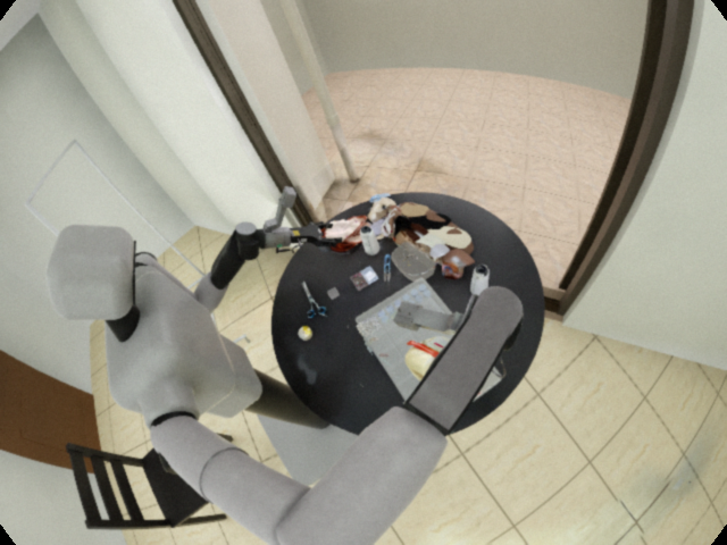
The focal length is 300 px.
what depth is the point at (287, 394) at
(in millimetres) Answer in JSON. -> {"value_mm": 898}
Distance between the chair located at (164, 484) and the point at (251, 109) please
(in millimetres) Answer in JSON. -> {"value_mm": 1907}
between the point at (696, 293) and the chair located at (164, 484) which is further from camera
Answer in JSON. -> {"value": "chair located at (164, 484)"}
how far is it the point at (490, 345) to the point at (426, 418)
(in millimetres) Answer in JSON. -> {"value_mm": 101}
Length of the straight line joining the point at (636, 204) and the point at (287, 394) (millimetres)? Answer in JSON. -> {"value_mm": 1295}
